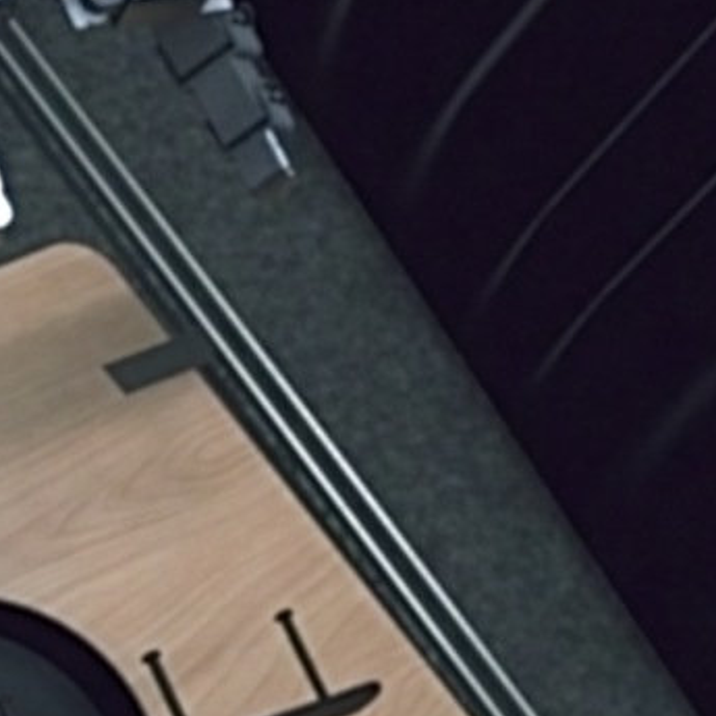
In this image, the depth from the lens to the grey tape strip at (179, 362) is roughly 1172 millimetres.
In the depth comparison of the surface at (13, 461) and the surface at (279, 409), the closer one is the surface at (13, 461).
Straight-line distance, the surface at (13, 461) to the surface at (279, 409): 1004 millimetres.
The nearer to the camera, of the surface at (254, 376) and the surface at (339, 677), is the surface at (339, 677).
